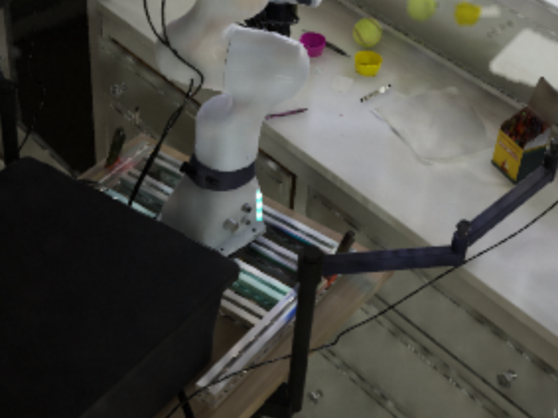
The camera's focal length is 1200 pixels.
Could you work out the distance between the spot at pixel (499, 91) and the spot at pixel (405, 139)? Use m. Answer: 0.26 m.
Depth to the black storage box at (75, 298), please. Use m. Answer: 1.76 m.
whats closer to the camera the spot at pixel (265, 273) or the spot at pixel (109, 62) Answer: The spot at pixel (265, 273).
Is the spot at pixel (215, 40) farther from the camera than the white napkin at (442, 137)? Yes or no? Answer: No.
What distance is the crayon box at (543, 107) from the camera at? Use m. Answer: 2.26 m.
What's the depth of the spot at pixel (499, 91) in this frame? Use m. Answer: 2.52 m.
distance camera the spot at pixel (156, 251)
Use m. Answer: 1.86 m.
